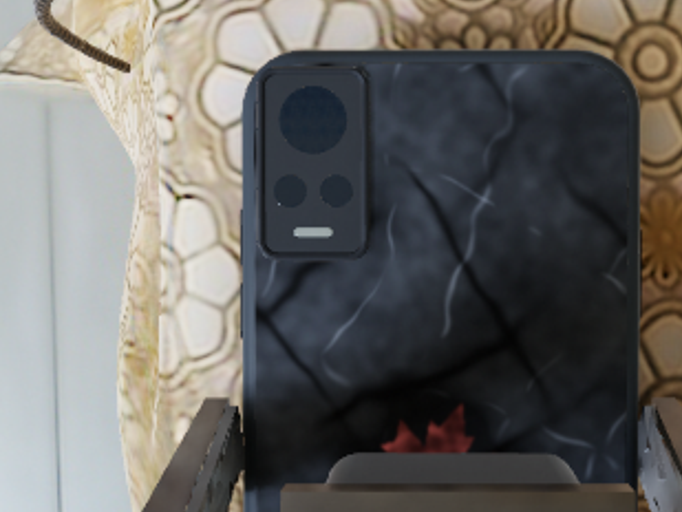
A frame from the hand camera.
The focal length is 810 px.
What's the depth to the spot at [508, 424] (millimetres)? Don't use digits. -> One hundred fifty millimetres.
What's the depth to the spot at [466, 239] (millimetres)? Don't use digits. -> One hundred forty-eight millimetres.
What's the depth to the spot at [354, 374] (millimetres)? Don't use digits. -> One hundred fifty-two millimetres.
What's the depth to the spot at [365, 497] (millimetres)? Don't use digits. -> Sixty-three millimetres.
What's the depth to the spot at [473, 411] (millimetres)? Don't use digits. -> One hundred fifty millimetres.
